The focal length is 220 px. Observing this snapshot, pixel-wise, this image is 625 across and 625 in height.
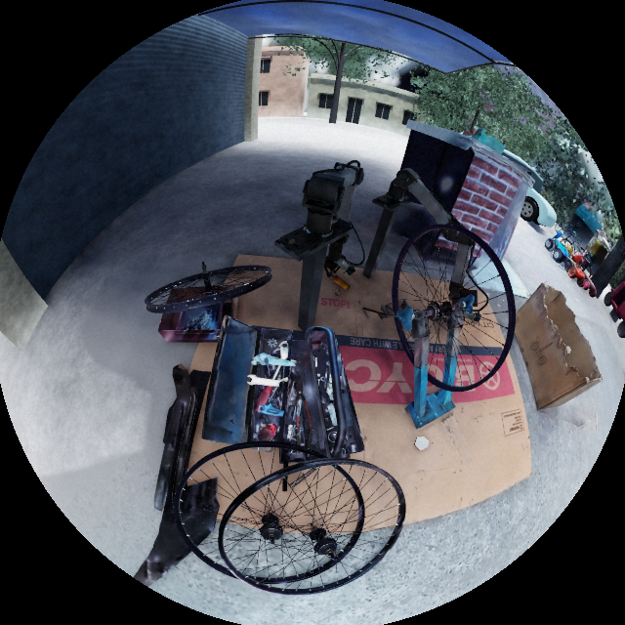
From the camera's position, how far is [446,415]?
675 millimetres

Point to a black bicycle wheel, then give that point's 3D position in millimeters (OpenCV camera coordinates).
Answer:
[325,544], at (31, 544, 311)

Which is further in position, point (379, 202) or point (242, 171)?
point (242, 171)

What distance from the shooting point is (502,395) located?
70.9cm

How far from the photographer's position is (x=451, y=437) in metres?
0.620

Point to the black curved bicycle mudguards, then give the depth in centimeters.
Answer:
(184, 393), 61.6 centimeters

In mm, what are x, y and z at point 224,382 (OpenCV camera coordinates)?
(-233, 184, 531)

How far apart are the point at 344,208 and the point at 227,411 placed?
76.9 cm

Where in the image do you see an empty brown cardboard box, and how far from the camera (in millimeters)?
[542, 337], 741 millimeters

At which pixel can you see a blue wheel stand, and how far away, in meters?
(430,408), 0.655 meters

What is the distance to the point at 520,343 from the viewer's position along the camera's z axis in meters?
0.911

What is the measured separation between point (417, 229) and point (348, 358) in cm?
130.7

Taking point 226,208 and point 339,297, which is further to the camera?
point 226,208

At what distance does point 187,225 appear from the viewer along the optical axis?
4.228 feet

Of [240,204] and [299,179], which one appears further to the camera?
[299,179]

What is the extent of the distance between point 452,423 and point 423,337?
420mm

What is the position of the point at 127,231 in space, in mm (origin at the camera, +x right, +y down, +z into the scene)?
(-1479, -644, 1242)

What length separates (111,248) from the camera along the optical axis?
1.112 meters

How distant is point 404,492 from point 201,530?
64.9cm

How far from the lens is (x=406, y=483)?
0.523m

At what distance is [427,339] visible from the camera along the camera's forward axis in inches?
23.07
